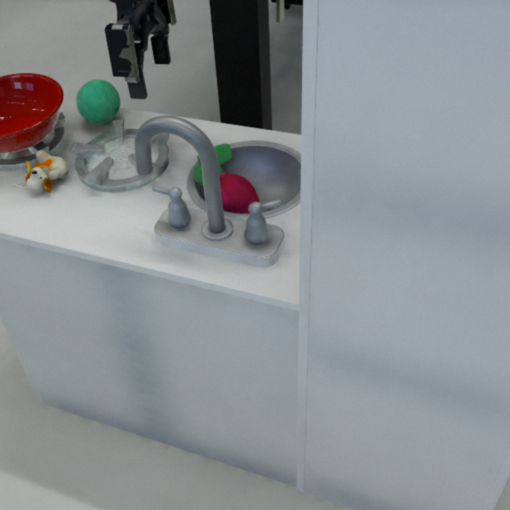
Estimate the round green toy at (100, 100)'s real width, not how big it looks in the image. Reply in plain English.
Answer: About 6.3 centimeters, judging by the image.
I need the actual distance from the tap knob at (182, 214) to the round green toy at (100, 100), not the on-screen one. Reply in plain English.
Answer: Roughly 27.7 centimeters.
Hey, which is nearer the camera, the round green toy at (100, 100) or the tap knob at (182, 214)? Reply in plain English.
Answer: The tap knob.
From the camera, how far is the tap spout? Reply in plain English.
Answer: Around 72.1 centimeters.
